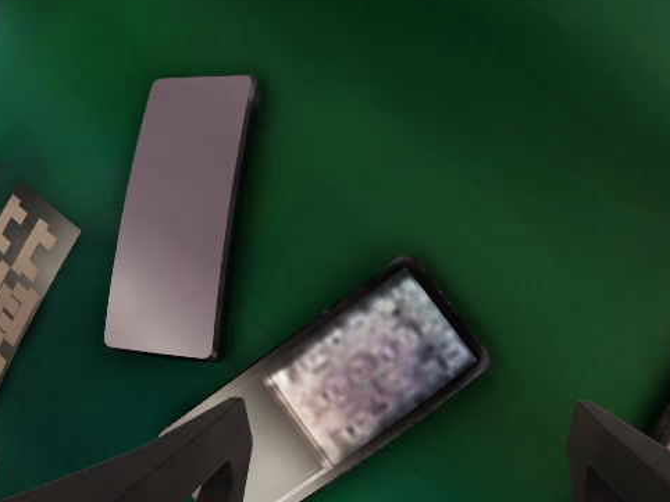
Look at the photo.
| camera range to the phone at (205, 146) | 223 millimeters. |
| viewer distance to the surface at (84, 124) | 252 millimeters. |
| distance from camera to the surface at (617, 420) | 87 millimeters. |
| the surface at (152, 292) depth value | 210 millimeters. |
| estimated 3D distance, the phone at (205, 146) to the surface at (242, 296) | 65 millimeters. |
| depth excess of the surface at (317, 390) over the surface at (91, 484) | 126 millimeters. |
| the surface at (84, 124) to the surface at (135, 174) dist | 58 millimeters. |
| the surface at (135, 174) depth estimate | 225 millimeters. |
